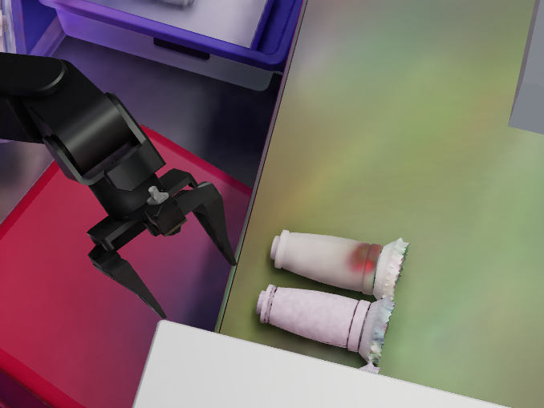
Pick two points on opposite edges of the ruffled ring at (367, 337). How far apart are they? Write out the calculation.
Physical span ≈ 6.2 cm
Endpoints: (366, 361), (383, 298)
Span in pixels = √((383 − 366)² + (361 − 298)²) = 65 px
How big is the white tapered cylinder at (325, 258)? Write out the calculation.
Physical span ≈ 10.5 cm
Endpoints: (271, 247), (375, 269)
Span in pixels = √((375 − 271)² + (269 − 247)²) = 106 px
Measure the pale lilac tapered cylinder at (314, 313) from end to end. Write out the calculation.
Physical span ≈ 10.5 cm
Endpoints: (258, 299), (362, 326)
Span in pixels = √((362 − 258)² + (326 − 299)²) = 107 px
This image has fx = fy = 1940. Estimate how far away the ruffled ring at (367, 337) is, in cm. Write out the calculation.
Distance from the camera = focal length × physical span / span in pixels = 1940 × 6.2 / 65 = 185.0 cm
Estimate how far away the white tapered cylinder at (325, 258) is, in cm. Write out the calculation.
Distance from the camera = focal length × physical span / span in pixels = 1940 × 10.5 / 106 = 192.2 cm
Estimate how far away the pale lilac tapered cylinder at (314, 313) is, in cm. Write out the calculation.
Distance from the camera = focal length × physical span / span in pixels = 1940 × 10.5 / 107 = 190.4 cm
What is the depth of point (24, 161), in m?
2.714
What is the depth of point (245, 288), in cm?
188.2
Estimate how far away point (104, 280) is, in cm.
214.1
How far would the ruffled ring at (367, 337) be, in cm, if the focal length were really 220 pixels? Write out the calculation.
Distance from the camera = focal length × physical span / span in pixels = 220 × 6.2 / 65 = 21.0 cm
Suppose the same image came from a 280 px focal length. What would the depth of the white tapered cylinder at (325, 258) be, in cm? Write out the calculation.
Distance from the camera = focal length × physical span / span in pixels = 280 × 10.5 / 106 = 27.7 cm
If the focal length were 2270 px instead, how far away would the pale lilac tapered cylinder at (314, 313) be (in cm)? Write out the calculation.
Distance from the camera = focal length × physical span / span in pixels = 2270 × 10.5 / 107 = 222.8 cm
